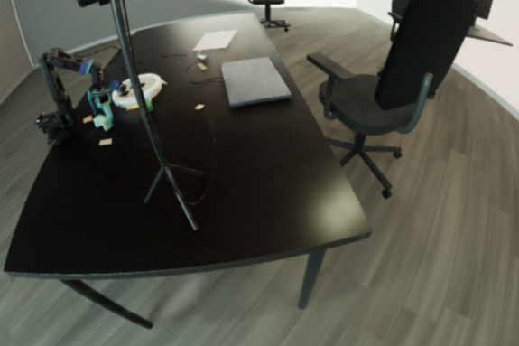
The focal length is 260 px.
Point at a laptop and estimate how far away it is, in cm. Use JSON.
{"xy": [255, 73], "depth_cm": 81.0}
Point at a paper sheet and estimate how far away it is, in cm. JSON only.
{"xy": [216, 37], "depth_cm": 113.8}
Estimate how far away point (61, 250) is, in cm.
35.7
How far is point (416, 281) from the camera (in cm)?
104.8
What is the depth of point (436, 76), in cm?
100.5
